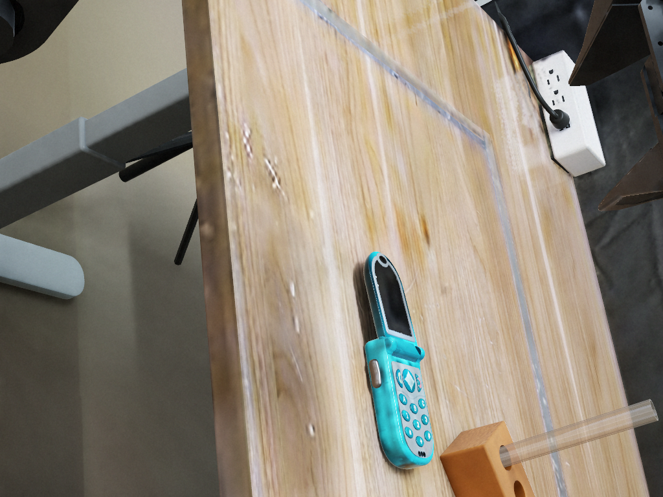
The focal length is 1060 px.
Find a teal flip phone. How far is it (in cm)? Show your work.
Pixel: (390, 407)
Edge pixels: (379, 252), (412, 468)
Size in pixels = sqrt((412 - 379)**2 + (468 - 252)**2) = 219 px
Physical size ~ 15.9 cm
Depth = focal length * physical size / size in pixels = 1060 * 15.9 / 219 = 77.0 cm
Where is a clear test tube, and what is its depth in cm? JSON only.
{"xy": [513, 452], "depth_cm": 78.2}
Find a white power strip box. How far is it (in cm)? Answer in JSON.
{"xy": [567, 114], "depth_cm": 128.8}
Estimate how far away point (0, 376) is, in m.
1.596
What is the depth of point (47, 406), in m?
1.656
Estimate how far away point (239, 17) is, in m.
0.747
